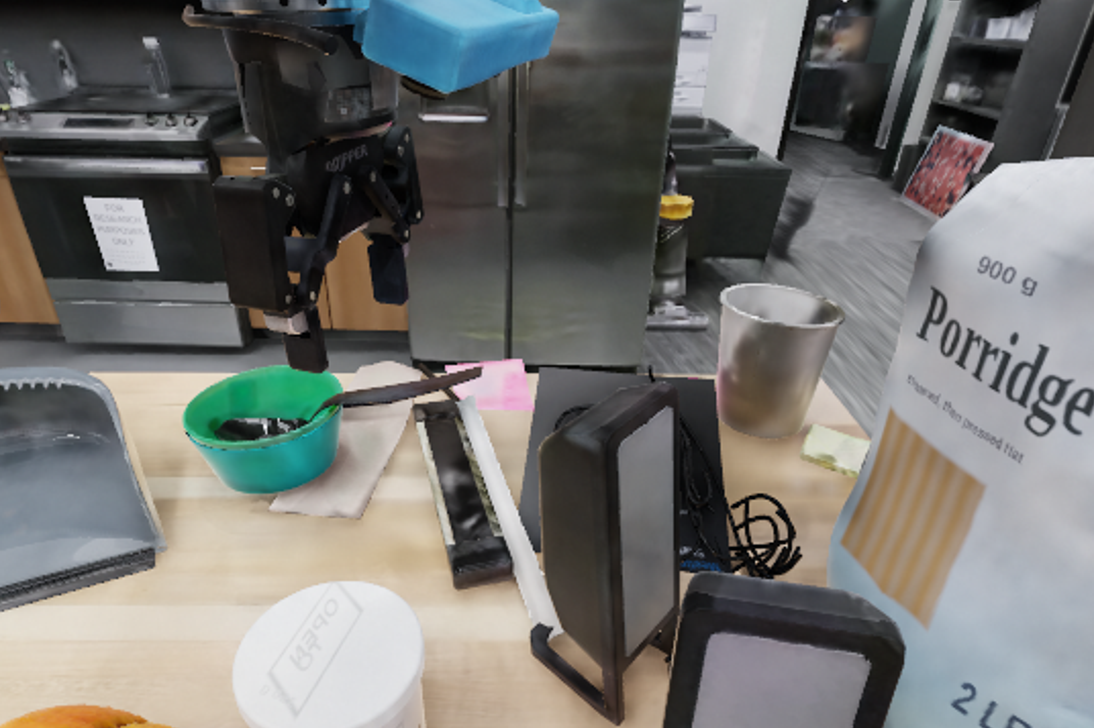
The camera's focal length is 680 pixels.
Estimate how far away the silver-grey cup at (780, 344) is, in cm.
58.7
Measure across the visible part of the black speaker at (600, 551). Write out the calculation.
True size ≈ 7.4 cm
Opposite edges: (541, 548), (679, 555)
Size in the image = √((679 - 541)² + (555 - 548)²) = 138 px
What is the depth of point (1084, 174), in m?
0.25
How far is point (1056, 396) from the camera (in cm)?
24.4
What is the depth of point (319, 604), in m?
0.31
